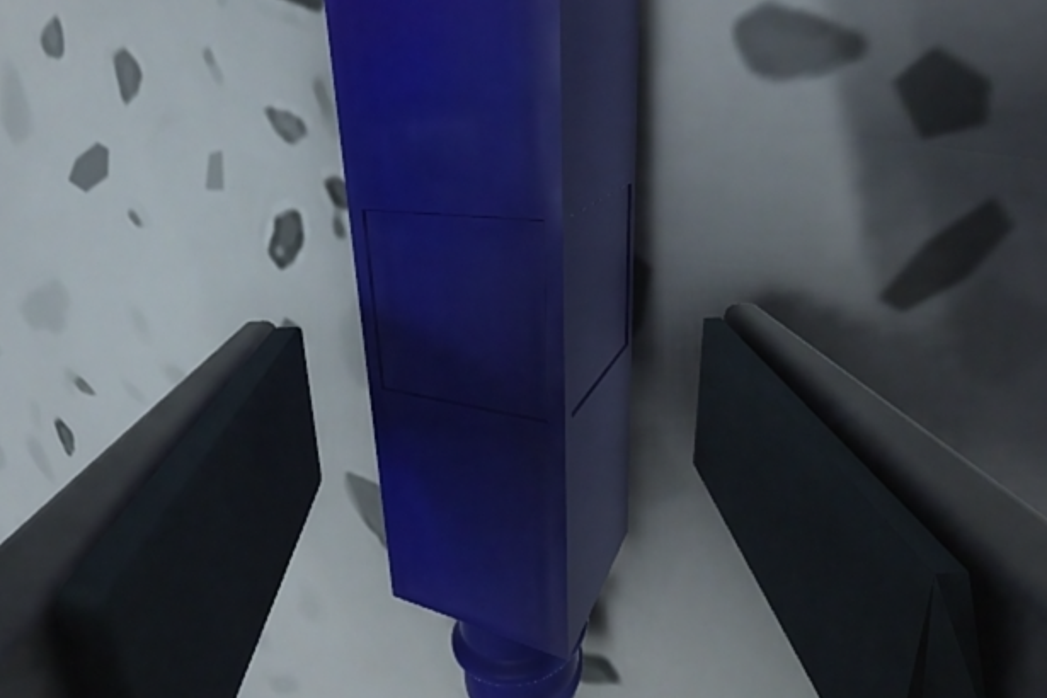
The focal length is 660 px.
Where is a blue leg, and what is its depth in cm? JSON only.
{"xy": [508, 305], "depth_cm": 7.9}
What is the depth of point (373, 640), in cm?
16.0
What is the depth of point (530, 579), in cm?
9.0
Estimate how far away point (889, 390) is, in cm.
9.0
